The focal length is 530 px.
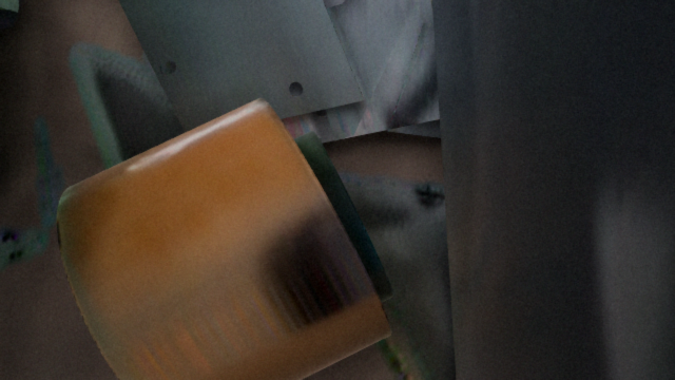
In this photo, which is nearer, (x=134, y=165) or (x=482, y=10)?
(x=482, y=10)

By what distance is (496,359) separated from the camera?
91 mm

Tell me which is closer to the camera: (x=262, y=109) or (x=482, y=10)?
(x=482, y=10)

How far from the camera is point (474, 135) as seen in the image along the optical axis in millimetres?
102

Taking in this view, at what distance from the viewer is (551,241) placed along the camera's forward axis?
0.208ft

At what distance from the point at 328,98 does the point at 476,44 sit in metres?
0.071

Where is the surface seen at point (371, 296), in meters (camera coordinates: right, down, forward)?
(0.007, 0.022, 0.108)

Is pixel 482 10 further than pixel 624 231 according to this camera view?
Yes

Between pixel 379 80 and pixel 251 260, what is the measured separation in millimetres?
85

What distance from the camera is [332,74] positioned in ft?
0.526

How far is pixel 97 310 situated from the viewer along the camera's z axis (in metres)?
0.101

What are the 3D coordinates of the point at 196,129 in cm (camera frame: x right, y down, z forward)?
(-3.3, -1.4, 12.4)

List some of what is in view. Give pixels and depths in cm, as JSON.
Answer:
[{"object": "brown tape roll", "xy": [143, 245], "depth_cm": 10.3}]

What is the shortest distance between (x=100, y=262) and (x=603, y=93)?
9.2cm

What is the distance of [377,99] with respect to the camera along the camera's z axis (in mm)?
166

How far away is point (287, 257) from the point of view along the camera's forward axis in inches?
4.04

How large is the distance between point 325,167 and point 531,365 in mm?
69

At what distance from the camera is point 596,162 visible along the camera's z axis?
0.167ft
